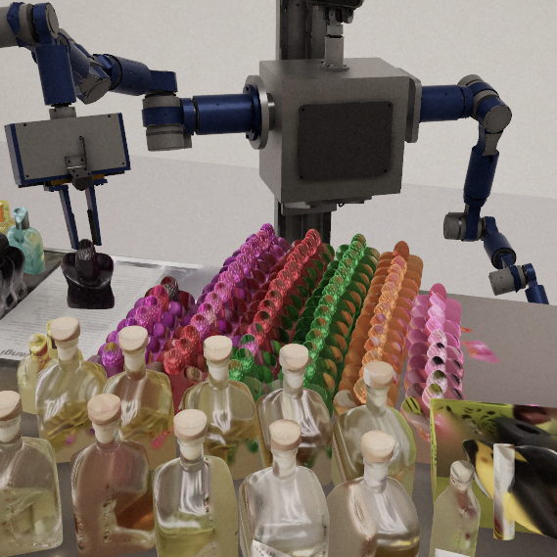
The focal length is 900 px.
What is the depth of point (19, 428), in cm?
91.1
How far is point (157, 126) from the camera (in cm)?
180.3
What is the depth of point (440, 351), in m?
1.160
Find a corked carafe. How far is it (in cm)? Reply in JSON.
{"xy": [99, 513], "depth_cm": 91.0}
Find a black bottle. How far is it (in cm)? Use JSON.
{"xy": [83, 283], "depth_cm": 131.8}
